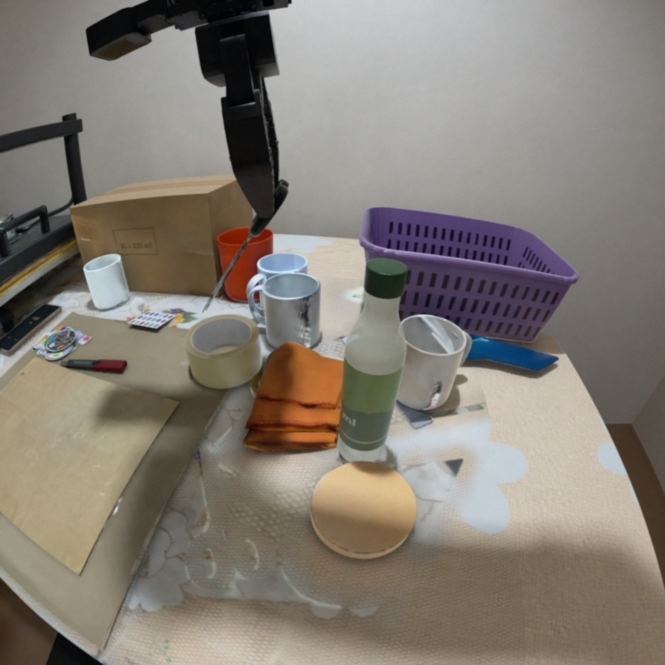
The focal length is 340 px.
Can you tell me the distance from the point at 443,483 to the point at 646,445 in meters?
1.700

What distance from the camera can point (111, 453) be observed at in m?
0.292

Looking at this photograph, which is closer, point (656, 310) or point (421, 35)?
point (421, 35)

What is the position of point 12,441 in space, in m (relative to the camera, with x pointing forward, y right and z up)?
(0.271, -0.406, -0.138)

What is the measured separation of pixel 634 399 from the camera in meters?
1.148

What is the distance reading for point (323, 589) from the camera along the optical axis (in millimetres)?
211

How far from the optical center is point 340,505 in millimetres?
260

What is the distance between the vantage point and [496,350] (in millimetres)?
442

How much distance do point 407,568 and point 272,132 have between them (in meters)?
0.403

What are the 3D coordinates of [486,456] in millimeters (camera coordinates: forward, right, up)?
(320, 166, -134)

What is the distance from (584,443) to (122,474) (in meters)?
0.531

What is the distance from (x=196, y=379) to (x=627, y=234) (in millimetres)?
1274

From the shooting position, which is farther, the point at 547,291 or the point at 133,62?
the point at 133,62

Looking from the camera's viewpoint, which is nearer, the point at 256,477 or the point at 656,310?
the point at 256,477

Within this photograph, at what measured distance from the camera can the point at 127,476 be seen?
0.273 meters

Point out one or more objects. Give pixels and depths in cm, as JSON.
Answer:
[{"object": "thick light orange disc", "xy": [363, 493], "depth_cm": 27.1}, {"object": "craft knife", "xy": [117, 367], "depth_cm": 39.3}, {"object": "orange folded cloth", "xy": [292, 413], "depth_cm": 33.1}, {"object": "grey brown sheet", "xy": [79, 596], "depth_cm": 16.2}, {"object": "light tan board", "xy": [78, 481], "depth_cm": 25.5}, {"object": "bottle", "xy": [359, 414], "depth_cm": 26.9}]

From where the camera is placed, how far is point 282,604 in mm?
198

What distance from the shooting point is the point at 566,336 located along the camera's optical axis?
1.032 meters
